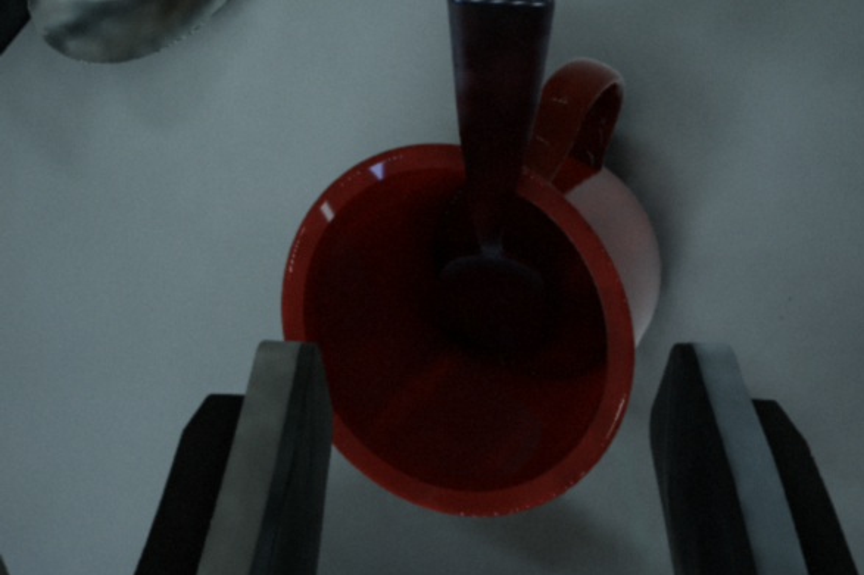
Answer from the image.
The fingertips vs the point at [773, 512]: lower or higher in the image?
Higher
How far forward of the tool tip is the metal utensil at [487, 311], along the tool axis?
104 mm
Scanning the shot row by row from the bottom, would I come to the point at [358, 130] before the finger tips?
No
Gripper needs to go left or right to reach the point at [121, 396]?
Left
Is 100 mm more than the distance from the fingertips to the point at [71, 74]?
No
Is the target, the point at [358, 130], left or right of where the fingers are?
Left
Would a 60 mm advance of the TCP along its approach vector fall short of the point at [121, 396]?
Yes
